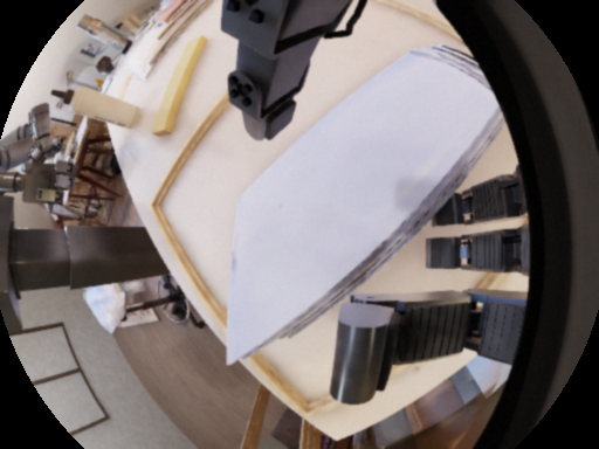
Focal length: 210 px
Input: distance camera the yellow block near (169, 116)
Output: ~0.291 meters
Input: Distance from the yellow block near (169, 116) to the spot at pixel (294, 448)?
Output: ~1.815 meters
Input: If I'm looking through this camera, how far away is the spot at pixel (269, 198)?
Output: ~0.196 meters
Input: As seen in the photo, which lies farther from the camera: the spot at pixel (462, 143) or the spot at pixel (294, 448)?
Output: the spot at pixel (294, 448)
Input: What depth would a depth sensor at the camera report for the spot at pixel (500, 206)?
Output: ~0.082 meters
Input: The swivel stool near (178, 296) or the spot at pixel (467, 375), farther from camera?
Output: the swivel stool near (178, 296)
